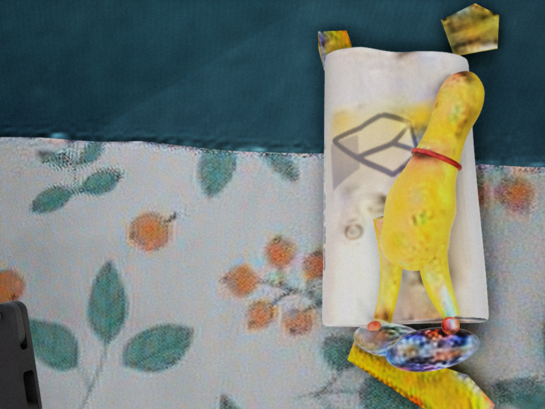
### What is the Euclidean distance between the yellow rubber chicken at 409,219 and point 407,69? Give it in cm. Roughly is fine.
9

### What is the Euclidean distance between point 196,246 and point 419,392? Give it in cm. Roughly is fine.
16

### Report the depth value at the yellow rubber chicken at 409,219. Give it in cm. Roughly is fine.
76

